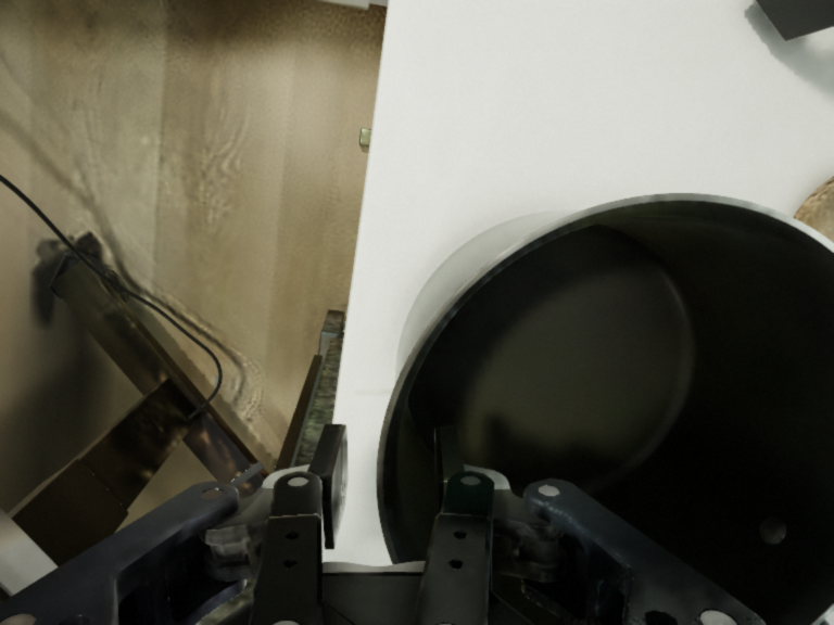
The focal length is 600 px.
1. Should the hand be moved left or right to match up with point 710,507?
right
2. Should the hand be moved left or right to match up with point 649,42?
right
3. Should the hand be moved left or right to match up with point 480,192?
right
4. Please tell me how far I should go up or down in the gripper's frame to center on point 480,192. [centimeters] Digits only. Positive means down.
-8.2
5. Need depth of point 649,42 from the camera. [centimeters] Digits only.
26.2
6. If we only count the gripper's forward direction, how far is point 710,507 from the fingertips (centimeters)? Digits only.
4.9
